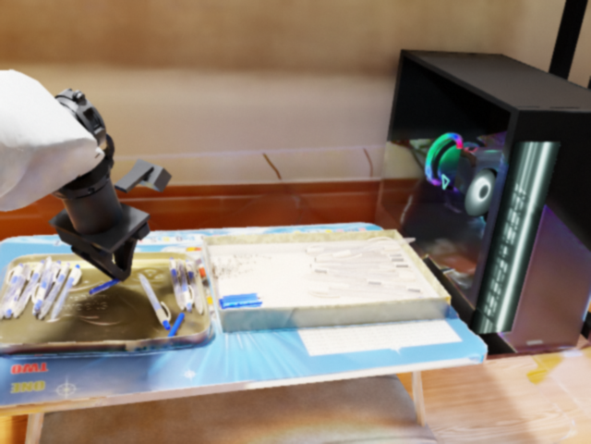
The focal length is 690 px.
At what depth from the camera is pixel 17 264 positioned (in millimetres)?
940

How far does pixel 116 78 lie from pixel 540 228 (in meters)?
0.853

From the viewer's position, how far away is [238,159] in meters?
1.508

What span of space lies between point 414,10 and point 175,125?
1.852 ft

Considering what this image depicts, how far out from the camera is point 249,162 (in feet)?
4.979

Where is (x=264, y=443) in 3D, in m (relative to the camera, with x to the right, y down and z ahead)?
(-0.042, 0.299, 0.925)

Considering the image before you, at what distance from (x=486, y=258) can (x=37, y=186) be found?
789 mm

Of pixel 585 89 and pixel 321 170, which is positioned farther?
pixel 321 170

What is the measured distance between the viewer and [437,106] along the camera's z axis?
4.965 ft

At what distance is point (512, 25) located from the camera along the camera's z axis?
1544 millimetres

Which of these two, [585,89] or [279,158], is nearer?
[585,89]

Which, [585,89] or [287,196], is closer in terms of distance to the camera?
[585,89]

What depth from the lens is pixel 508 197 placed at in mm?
1115

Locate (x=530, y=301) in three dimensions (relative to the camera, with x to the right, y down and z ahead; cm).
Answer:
(42.1, 14.1, 122.8)

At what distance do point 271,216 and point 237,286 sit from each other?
0.628 meters

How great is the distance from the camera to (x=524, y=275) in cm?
119.5

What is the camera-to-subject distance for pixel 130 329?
838 mm

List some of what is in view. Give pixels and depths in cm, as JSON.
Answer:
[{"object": "pen", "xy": [47, 263], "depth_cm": 93.0}, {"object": "shallow rectangular box", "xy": [272, 280], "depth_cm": 98.0}]
